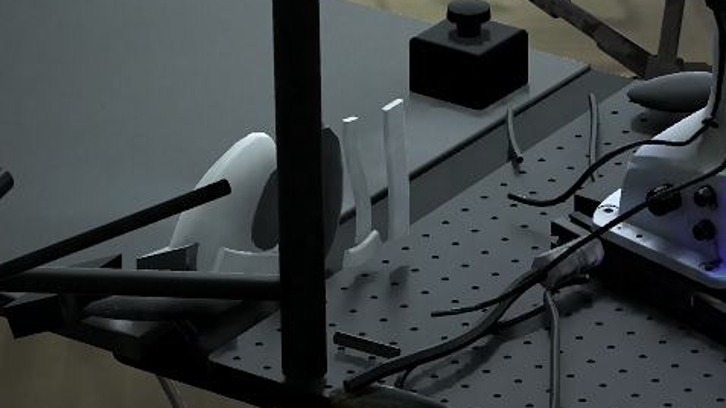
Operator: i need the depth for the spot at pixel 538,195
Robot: approx. 4.04 m
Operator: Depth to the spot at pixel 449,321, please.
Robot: approx. 3.83 m
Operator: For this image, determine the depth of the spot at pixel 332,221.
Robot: approx. 3.92 m
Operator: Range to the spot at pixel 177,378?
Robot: approx. 3.82 m
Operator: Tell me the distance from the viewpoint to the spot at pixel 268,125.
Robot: approx. 4.20 m
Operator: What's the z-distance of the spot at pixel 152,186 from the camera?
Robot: approx. 4.08 m
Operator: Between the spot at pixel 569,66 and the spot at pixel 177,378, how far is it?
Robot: approx. 0.65 m
